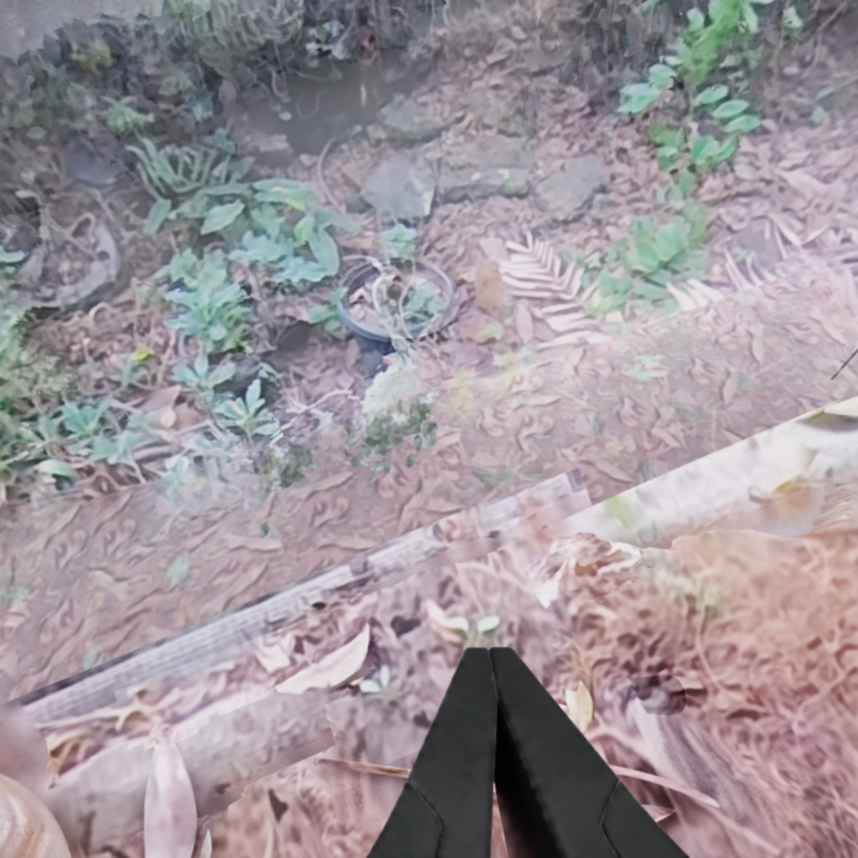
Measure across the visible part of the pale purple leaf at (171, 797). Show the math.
Actual size ≈ 2.5 cm
Edge pixels: (145, 797), (194, 797)
Apparent size = 194 - 145 = 49 px
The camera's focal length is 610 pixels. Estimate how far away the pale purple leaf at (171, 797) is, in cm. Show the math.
Depth = focal length · actual size / apparent size = 610 · 2.5 / 49 = 31.1 cm
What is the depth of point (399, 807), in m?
0.072
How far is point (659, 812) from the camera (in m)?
0.241
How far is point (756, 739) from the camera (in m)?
0.289
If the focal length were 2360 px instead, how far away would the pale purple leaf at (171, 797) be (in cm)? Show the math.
Depth = focal length · actual size / apparent size = 2360 · 2.5 / 49 = 120.4 cm
